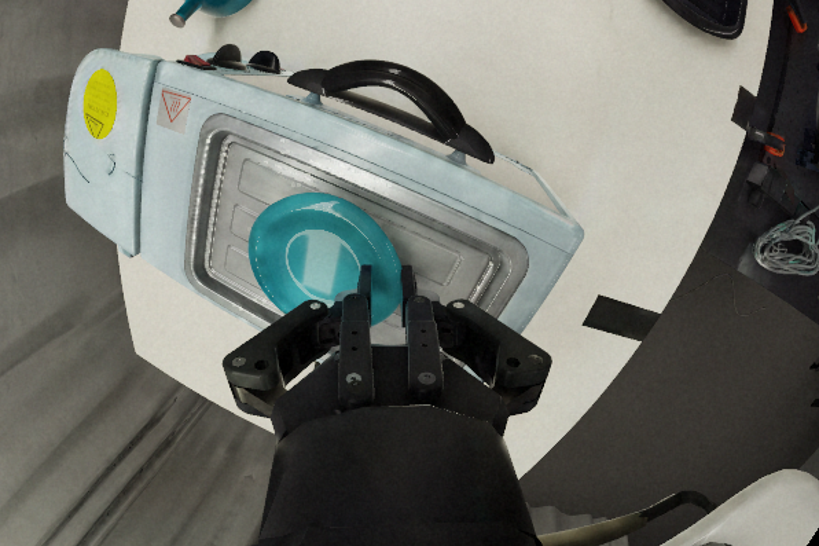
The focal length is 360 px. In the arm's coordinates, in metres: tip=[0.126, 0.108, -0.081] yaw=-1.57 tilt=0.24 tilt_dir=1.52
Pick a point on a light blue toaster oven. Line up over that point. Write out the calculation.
Light blue toaster oven: at (127, 183)
Where the gripper would land: (392, 266)
Offset right in the picture ~ -0.225 m
Offset up in the picture ~ 0.053 m
Picture right, in the arm's axes = (cos(yaw), sin(yaw)) = (cos(-1.57), sin(-1.57)) = (0.001, -1.000)
Picture up, in the arm's axes = (-sin(yaw), cos(yaw)) = (1.000, 0.001)
Move = offset right * picture right + offset up * picture up = -0.225 * (0.001, -1.000) + 0.053 * (1.000, 0.001) = (0.053, 0.225) m
Target = tip + move = (0.126, 0.108) + (0.053, 0.225) = (0.179, 0.333) m
Length of the move = sqrt(0.053**2 + 0.225**2) = 0.231 m
Lined up to begin with (within 0.02 m)? 0.231 >= 0.02, so no
